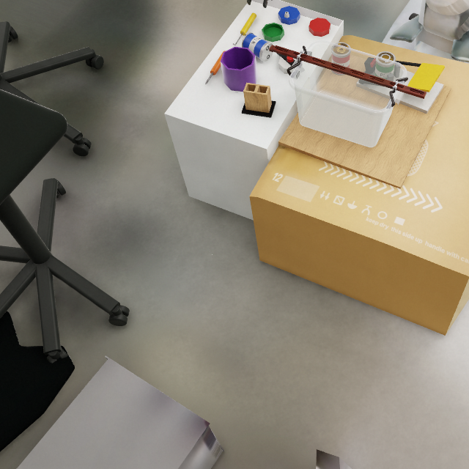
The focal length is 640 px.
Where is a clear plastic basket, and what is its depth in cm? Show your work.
Location: (351, 97)
Endpoints: (328, 134), (354, 49)
Size in pixels = sqrt((354 - 328)^2 + (134 - 49)^2) = 89 px
True size ≈ 22.1 cm
Depth = focal length * true size / size in pixels = 640 * 22.1 / 89 = 158.9 cm
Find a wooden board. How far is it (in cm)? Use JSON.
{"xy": [394, 145], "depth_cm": 164.0}
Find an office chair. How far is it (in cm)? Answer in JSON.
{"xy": [24, 135], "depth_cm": 131.5}
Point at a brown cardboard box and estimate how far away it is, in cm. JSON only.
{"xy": [434, 235], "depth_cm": 150.4}
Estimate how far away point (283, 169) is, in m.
1.612
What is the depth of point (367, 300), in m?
1.766
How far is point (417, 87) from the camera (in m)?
1.654
